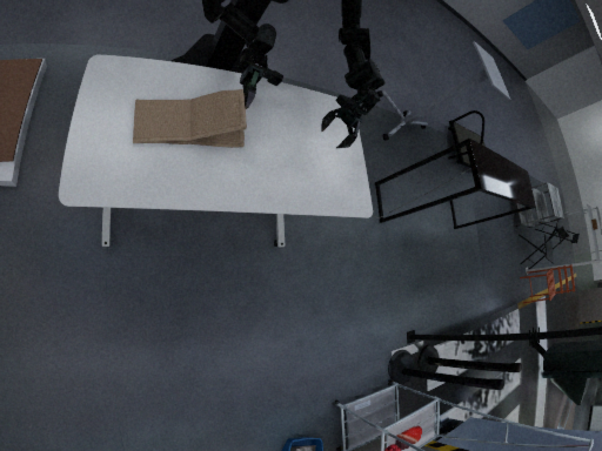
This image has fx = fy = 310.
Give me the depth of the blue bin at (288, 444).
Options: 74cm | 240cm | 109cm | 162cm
162cm
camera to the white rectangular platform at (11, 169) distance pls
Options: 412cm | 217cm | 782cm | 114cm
114cm
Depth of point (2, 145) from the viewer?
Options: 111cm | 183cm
111cm
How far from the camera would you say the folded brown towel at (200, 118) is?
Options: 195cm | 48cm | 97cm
97cm
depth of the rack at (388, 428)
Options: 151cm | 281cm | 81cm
151cm
